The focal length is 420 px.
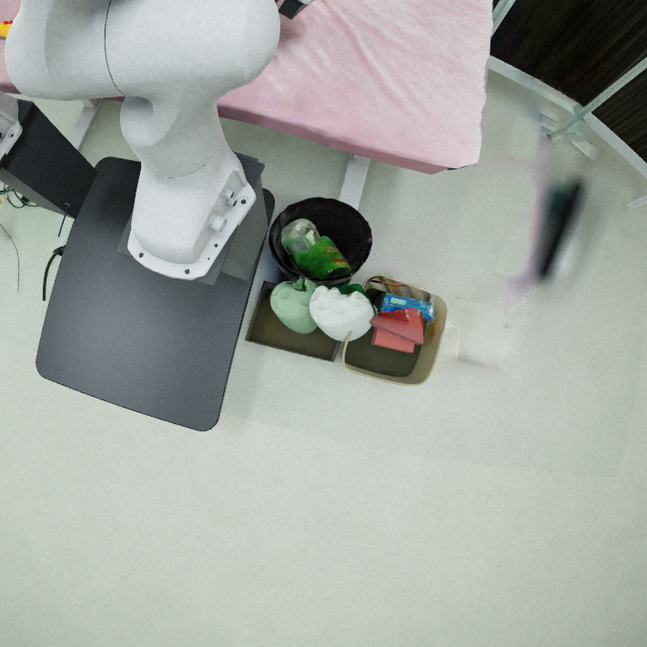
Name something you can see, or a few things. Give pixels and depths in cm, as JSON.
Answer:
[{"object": "red block", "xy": [392, 324], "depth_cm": 108.6}, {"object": "plastic packaging", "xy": [303, 227], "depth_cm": 107.6}]

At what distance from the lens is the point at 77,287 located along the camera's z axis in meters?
1.108

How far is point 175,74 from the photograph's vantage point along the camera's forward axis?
262 mm

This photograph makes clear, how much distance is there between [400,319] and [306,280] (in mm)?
272

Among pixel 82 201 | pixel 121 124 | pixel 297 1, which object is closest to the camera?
pixel 121 124

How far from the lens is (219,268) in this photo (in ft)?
1.928

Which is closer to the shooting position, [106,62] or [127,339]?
[106,62]

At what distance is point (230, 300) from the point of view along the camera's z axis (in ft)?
3.754

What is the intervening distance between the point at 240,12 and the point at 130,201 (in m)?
1.062

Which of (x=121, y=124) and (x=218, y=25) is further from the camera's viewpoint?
(x=121, y=124)

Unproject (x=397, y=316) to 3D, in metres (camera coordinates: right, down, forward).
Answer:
(0.195, -0.019, 1.088)

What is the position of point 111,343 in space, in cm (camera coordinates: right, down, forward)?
(-62.0, 6.2, 110.6)

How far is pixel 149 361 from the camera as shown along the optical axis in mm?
1112

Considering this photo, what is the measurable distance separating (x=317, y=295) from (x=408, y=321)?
26.2 cm

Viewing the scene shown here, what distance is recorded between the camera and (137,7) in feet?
0.720

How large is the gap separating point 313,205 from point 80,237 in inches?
28.82

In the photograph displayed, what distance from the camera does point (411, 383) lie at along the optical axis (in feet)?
3.520

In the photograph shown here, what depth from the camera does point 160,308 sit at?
112.6 centimetres
